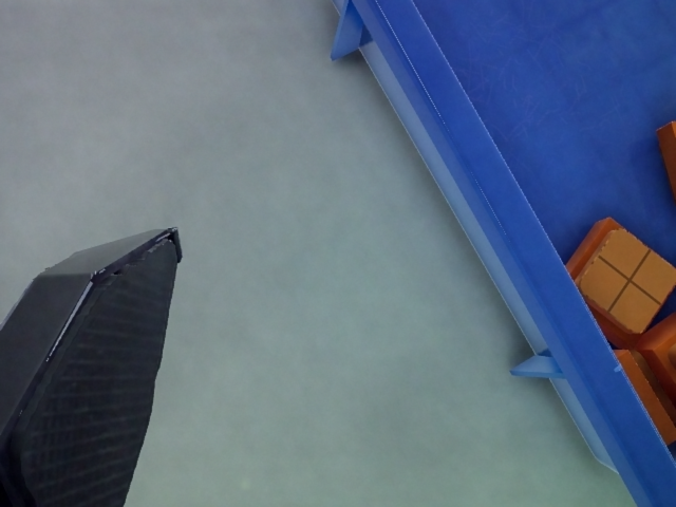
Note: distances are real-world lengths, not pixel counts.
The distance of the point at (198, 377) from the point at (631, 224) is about 16.0cm.
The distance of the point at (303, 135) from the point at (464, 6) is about 7.6cm.
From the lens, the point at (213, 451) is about 21.7cm away.
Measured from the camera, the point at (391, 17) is 17.8cm away.
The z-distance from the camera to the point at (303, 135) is 23.6cm.
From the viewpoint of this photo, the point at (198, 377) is 22.0cm away.
